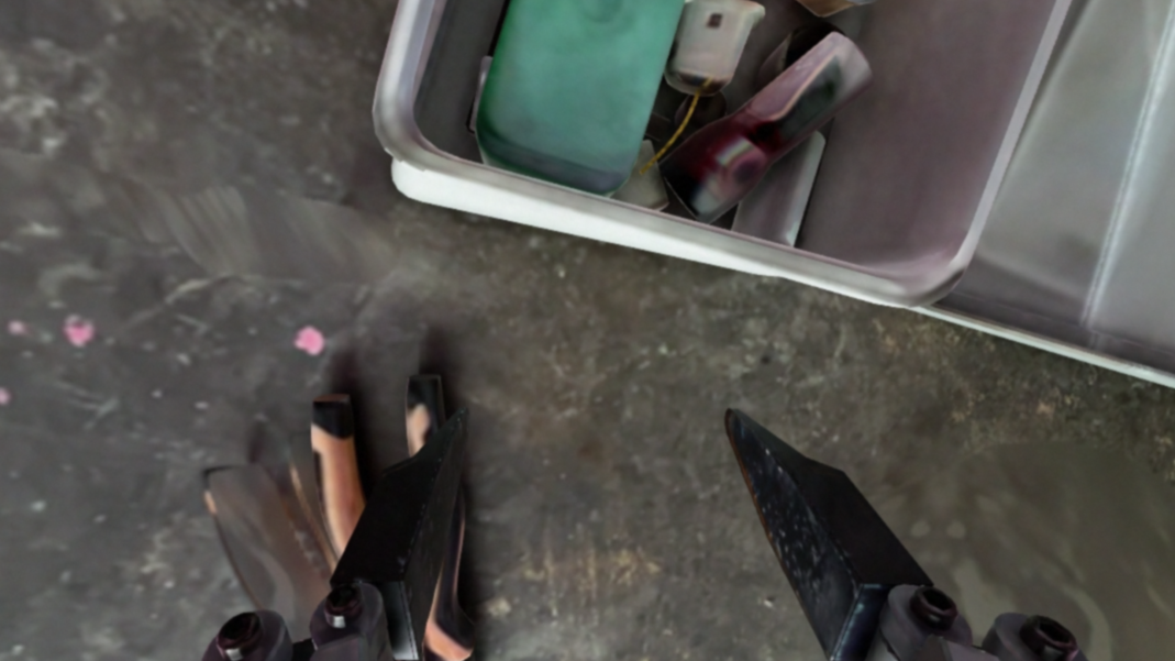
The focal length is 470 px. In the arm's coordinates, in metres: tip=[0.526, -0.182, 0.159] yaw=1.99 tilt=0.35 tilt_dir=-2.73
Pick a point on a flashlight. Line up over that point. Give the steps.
Flashlight: pixel (705, 162)
Spot straight below the gripper: (578, 357)
Error right in the picture: about 0.049 m
Error up in the picture: about 0.085 m
Picture right, in the arm's axes = (cos(yaw), sin(yaw)) = (cos(1.99), sin(1.99)) = (-0.407, 0.913)
Picture up, in the arm's axes = (-sin(yaw), cos(yaw)) = (-0.913, -0.407)
Move = error right * picture right + error up * picture up = 0.049 * (-0.407, 0.913) + 0.085 * (-0.913, -0.407) = (-0.098, 0.010) m
Goal = tip + move = (0.526, -0.182) + (-0.098, 0.010) = (0.428, -0.172) m
Distance to move = sqrt((-0.098)^2 + 0.010^2) = 0.099 m
Lined up before the move (within 0.02 m)? 0.099 >= 0.02, so no
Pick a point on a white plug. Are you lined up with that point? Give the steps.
White plug: pixel (689, 61)
Spot straight below the gripper: (578, 357)
Error right in the picture: about 0.044 m
Error up in the picture: about 0.127 m
Picture right, in the arm's axes = (cos(yaw), sin(yaw)) = (cos(1.99), sin(1.99)) = (-0.407, 0.913)
Picture up, in the arm's axes = (-sin(yaw), cos(yaw)) = (-0.913, -0.407)
Move = error right * picture right + error up * picture up = 0.044 * (-0.407, 0.913) + 0.127 * (-0.913, -0.407) = (-0.134, -0.012) m
Goal = tip + move = (0.526, -0.182) + (-0.134, -0.012) = (0.392, -0.194) m
Distance to move = sqrt((-0.134)^2 + (-0.012)^2) = 0.135 m
Lined up (within 0.02 m)? 0.135 >= 0.02, so no
